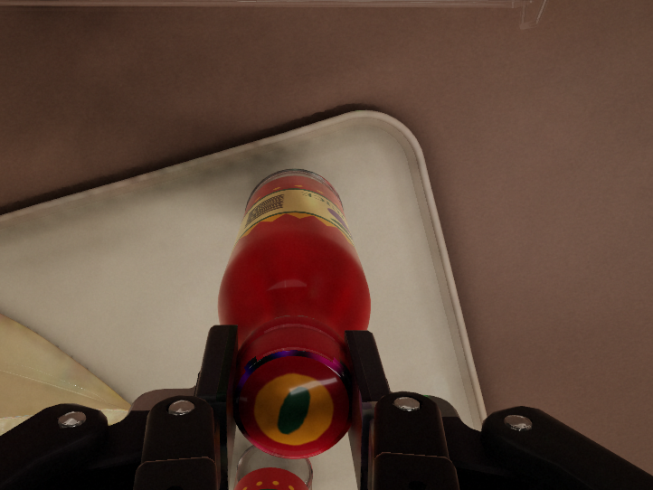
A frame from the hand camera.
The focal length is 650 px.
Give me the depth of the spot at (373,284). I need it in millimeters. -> about 386 millimeters
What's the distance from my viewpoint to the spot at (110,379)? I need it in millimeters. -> about 399 millimeters
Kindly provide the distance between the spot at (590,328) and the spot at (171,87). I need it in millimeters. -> about 284 millimeters
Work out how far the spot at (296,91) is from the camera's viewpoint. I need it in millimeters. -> about 359 millimeters
